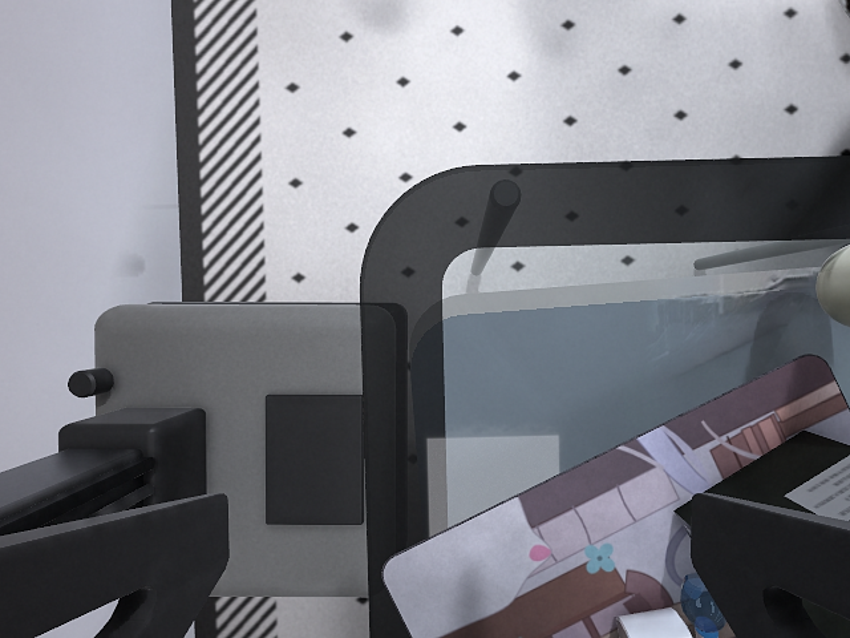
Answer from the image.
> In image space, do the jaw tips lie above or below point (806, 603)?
Above.
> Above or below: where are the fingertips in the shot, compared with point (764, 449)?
Below.
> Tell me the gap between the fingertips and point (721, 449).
About 271 millimetres.
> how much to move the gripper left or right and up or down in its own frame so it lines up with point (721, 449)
197 millimetres right / 63 millimetres down.
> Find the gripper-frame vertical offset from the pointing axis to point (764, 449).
63 millimetres down.
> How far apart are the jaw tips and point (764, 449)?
About 295 millimetres.
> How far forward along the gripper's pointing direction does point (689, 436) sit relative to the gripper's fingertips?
About 175 millimetres.
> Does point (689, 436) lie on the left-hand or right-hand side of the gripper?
Right.
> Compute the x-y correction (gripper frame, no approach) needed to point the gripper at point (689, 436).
173 millimetres right / 53 millimetres down.
